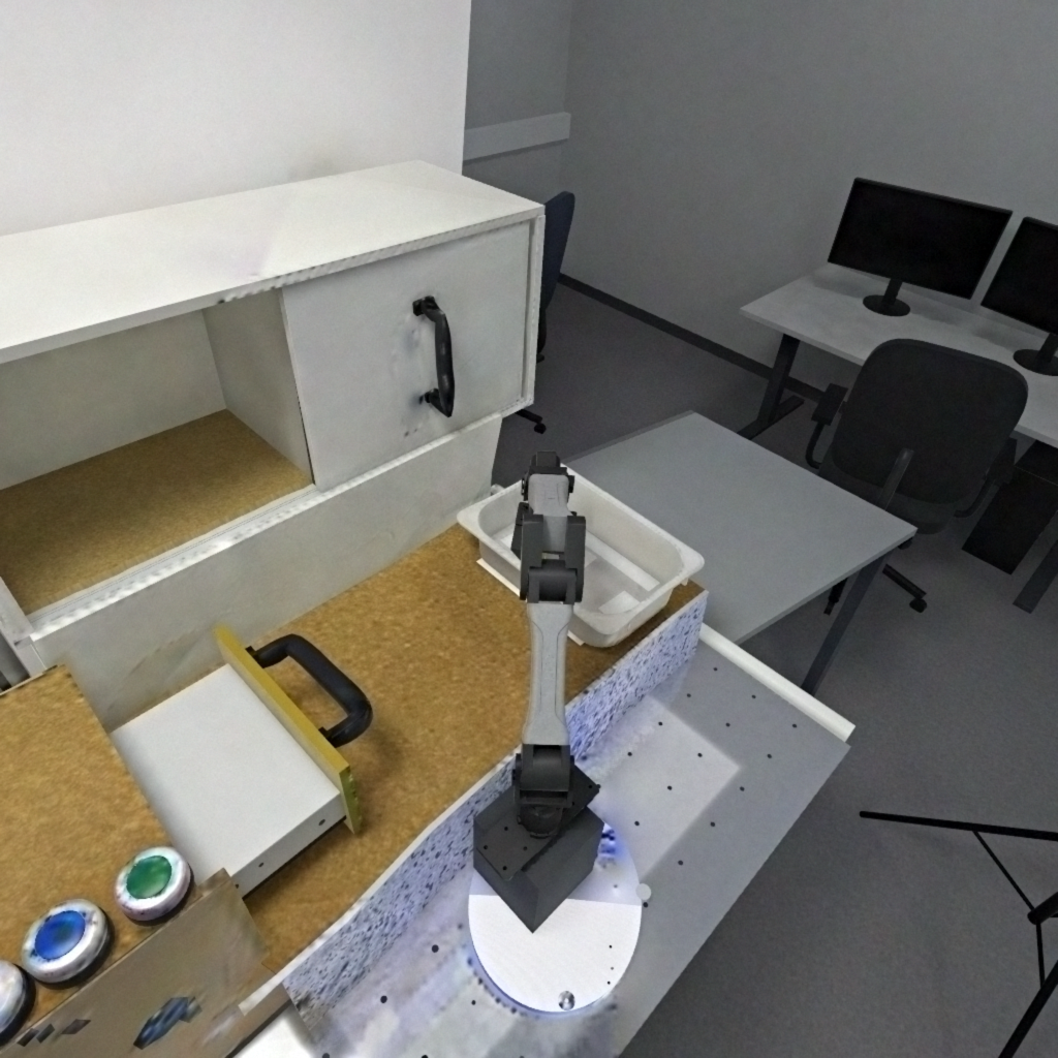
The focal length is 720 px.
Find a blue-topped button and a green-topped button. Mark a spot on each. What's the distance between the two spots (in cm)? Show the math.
Blue-topped button: pixel (101, 944), depth ~ 70.3 cm
Green-topped button: pixel (156, 905), depth ~ 72.0 cm
Offset in the image plane ~ 5.4 cm
Depth offset = 72.0 - 70.3 = 1.7 cm
Straight-line distance = sqrt(offset in the image plane**2 + depth offset**2) = sqrt(5.4**2 + 1.7**2) = 5.7 cm
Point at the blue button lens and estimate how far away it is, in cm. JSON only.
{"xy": [70, 928], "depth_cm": 69.5}
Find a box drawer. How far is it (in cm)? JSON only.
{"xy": [235, 771], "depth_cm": 98.8}
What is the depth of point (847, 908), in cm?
197.0
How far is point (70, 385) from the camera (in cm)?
118.8
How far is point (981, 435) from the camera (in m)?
2.172
